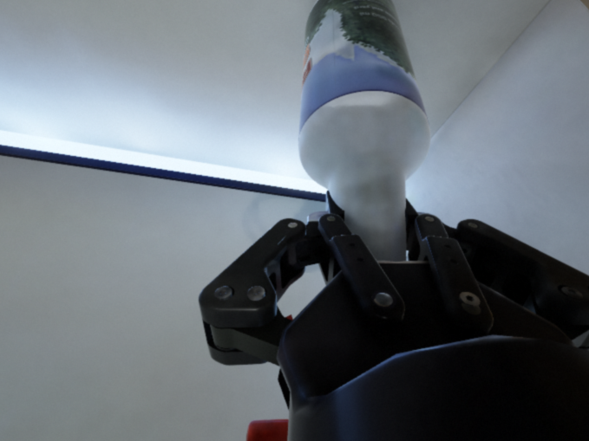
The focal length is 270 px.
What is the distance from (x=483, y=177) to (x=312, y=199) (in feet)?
0.906

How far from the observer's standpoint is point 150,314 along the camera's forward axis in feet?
1.238

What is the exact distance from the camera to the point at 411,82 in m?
0.150

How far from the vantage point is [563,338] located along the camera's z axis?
0.220 ft

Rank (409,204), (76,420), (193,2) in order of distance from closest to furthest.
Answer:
1. (409,204)
2. (193,2)
3. (76,420)

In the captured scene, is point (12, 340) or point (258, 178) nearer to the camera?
point (12, 340)

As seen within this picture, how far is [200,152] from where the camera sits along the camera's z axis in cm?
47.2

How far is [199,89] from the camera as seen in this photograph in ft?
1.176

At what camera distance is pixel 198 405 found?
1.129 feet

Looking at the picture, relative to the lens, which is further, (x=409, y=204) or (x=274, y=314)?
(x=409, y=204)

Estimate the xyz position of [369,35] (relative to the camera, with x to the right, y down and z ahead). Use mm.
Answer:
(49, -119, 160)

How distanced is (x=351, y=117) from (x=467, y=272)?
9.3 centimetres

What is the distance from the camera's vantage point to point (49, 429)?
0.319 metres

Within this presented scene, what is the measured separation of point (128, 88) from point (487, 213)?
18.68 inches

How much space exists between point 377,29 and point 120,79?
33.9cm

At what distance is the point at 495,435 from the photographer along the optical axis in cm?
3.0

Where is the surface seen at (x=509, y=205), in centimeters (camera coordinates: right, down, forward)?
(22.6, -1.6, 25.2)
